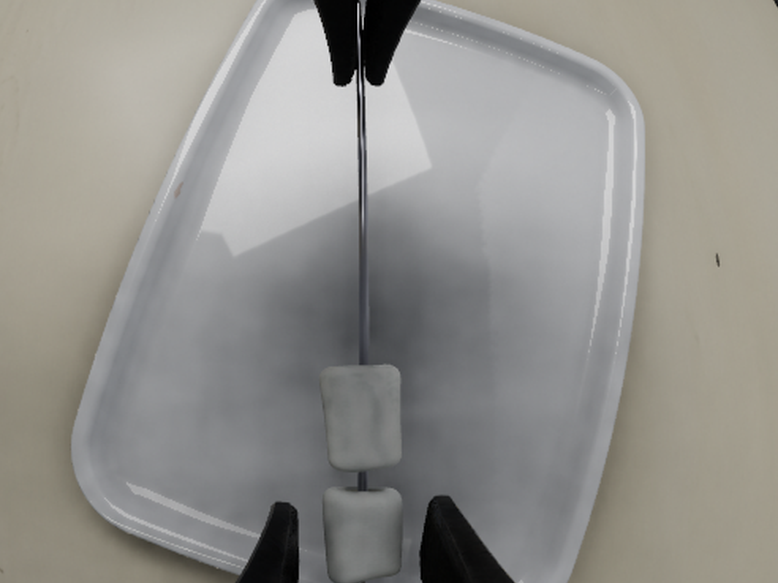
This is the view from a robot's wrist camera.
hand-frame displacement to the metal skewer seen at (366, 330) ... 0.1 cm to the right, then 4.2 cm up, then 2.7 cm forward.
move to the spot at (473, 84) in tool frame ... 5.9 cm to the right, then 10.9 cm up, then 14.2 cm forward.
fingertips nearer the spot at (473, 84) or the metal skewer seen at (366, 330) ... The metal skewer seen at (366, 330).
